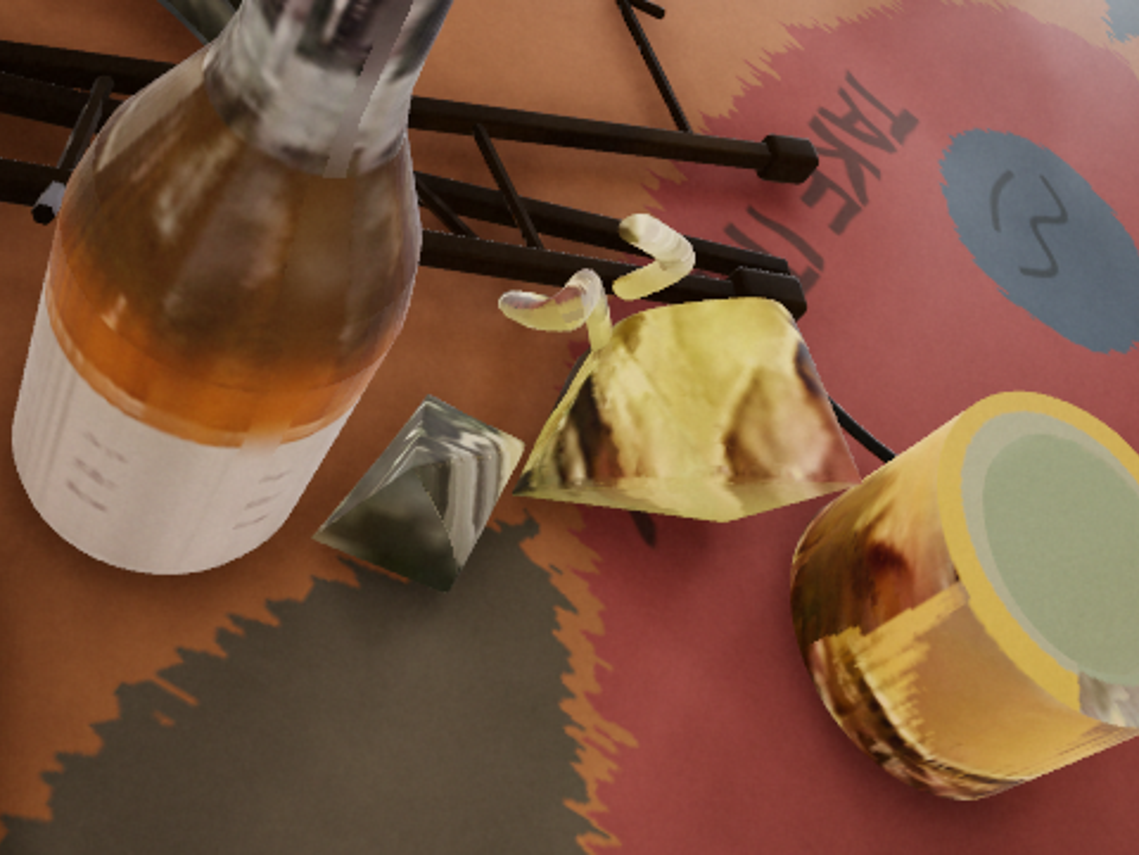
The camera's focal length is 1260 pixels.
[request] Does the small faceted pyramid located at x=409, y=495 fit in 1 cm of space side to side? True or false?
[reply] false
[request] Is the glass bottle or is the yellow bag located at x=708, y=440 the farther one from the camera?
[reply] yellow bag
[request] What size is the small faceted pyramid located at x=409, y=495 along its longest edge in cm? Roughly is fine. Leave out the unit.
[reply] 3
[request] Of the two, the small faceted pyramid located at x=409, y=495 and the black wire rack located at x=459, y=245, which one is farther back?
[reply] black wire rack
